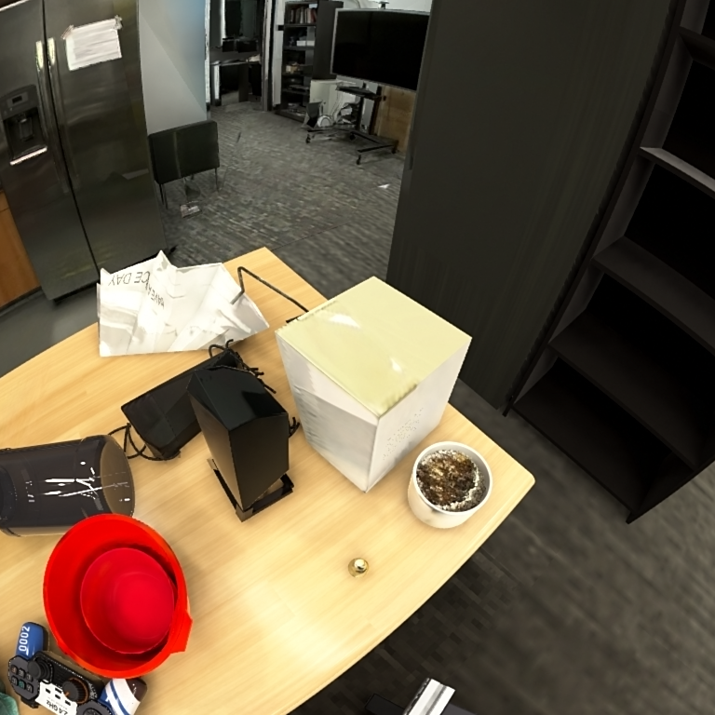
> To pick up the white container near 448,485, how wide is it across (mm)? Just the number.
91
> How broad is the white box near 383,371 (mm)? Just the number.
181
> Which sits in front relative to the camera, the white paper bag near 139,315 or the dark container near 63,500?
dark container
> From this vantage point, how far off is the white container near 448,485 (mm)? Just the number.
374
